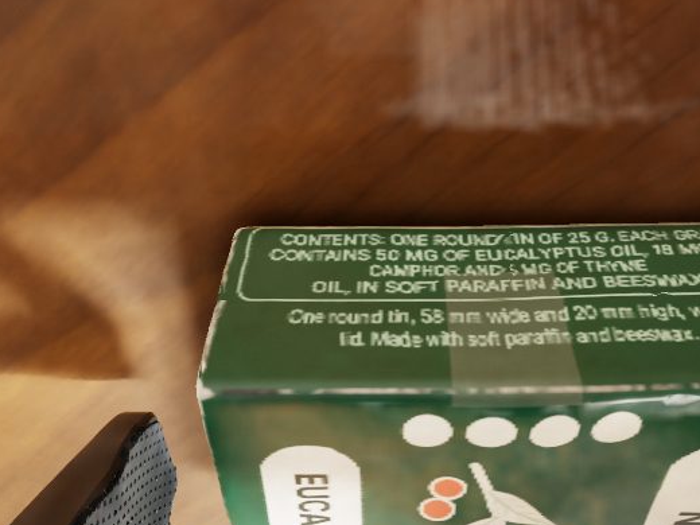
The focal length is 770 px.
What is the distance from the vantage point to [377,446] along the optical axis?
0.249 ft

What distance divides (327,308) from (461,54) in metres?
0.029

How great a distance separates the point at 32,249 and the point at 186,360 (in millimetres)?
25

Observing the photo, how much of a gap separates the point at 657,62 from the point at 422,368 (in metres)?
0.038

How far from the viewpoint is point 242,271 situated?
0.273ft

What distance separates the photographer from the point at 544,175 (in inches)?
3.35

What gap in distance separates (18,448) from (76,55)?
0.071 metres

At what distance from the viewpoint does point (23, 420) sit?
118 mm

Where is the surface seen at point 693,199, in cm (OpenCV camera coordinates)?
(3.9, -0.7, 8.7)

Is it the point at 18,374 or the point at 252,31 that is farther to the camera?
the point at 18,374

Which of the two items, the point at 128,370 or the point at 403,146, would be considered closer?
the point at 403,146

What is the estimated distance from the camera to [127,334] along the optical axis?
0.104 metres

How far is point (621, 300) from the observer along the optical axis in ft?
0.259

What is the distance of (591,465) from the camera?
0.078 m

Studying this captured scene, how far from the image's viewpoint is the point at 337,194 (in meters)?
0.088

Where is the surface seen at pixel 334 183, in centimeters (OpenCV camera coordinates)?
(-0.2, -0.9, 8.7)
